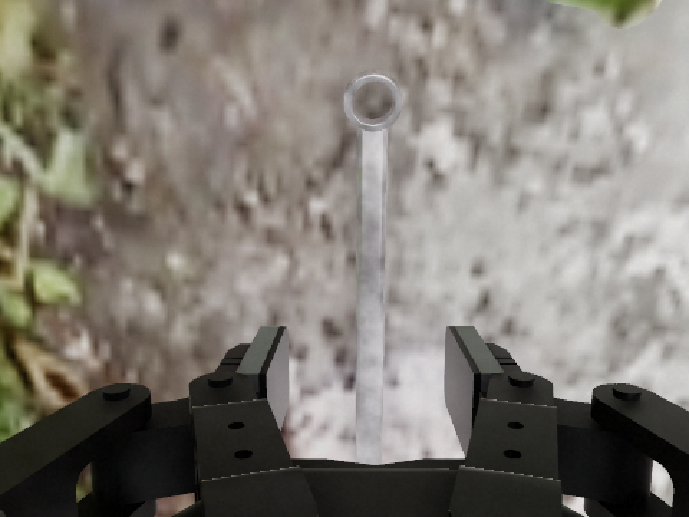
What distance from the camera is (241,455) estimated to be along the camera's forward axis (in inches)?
3.48

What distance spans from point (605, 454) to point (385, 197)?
0.094 meters

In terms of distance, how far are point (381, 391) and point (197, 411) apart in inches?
4.32

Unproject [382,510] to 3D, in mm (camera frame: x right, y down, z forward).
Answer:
(5, 33, 84)

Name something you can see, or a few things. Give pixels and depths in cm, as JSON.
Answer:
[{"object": "silver combination wrench", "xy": [373, 171], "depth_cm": 18.2}]

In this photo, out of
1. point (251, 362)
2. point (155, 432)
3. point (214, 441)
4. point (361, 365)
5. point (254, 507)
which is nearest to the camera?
point (254, 507)

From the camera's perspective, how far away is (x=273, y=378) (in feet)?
0.467

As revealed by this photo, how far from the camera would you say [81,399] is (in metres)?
0.117

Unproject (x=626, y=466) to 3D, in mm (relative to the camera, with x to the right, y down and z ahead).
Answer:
(51, 38, 115)

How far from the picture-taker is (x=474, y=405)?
0.133 meters

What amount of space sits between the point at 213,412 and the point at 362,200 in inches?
3.82

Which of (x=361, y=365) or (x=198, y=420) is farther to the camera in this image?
(x=361, y=365)

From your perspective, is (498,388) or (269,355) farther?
(269,355)

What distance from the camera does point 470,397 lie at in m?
0.136

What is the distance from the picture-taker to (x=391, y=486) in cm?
9.0

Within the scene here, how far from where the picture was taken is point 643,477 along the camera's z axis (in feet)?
0.379

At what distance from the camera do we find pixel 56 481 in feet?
0.318

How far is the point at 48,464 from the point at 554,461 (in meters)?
0.073
